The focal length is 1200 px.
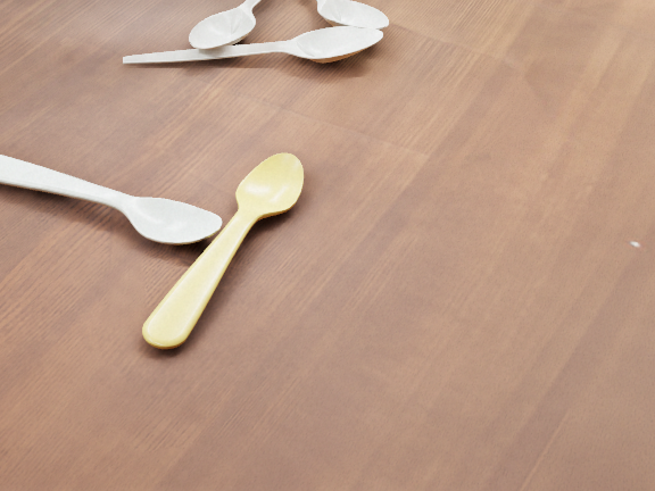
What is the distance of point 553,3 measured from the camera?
85.6cm

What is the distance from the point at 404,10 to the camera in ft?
2.75

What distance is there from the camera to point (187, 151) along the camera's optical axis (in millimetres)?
693

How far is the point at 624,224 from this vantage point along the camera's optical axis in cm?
66.4

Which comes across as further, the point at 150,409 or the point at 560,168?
the point at 560,168

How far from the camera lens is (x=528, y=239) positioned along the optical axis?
0.65 m

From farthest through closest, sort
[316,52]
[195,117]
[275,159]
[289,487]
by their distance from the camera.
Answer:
[316,52], [195,117], [275,159], [289,487]

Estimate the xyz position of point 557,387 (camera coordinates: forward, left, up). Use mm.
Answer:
(565, -108, -67)

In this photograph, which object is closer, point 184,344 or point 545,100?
point 184,344

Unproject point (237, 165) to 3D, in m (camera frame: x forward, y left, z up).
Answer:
(0.686, 0.052, 0.046)

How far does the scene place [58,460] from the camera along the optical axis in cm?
51.3

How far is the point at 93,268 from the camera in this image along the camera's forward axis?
610 millimetres

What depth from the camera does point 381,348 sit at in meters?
0.58

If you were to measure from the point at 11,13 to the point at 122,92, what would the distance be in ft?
0.41

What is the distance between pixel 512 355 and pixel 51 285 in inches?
9.09

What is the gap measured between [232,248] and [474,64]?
257mm

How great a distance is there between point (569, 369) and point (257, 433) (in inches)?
6.09
